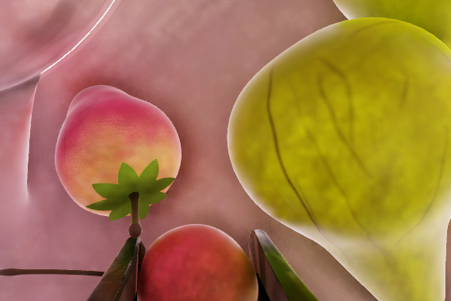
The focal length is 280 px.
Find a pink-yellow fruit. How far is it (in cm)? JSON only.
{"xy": [103, 161], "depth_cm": 10.0}
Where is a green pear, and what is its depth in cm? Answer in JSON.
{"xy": [368, 89], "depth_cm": 5.4}
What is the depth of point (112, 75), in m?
0.140
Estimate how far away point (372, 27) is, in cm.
6.0
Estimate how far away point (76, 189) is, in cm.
10.6
